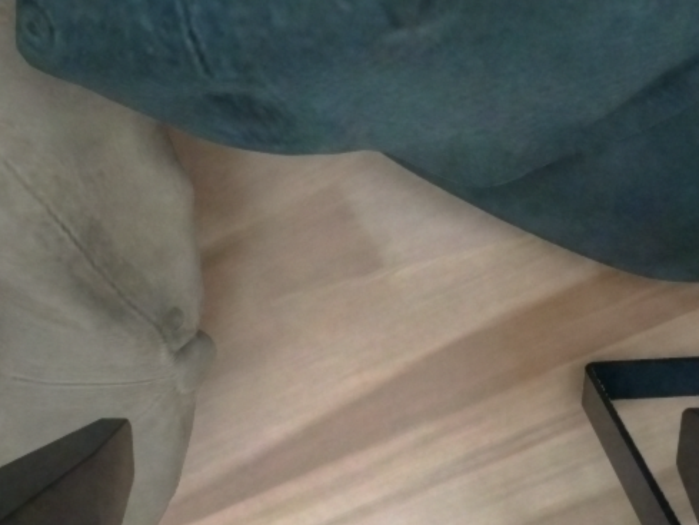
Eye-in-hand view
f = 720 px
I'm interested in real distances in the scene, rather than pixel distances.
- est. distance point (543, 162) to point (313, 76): 0.074 meters
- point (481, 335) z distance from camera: 0.236 meters
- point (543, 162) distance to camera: 0.166 meters
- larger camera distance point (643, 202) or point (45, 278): point (643, 202)
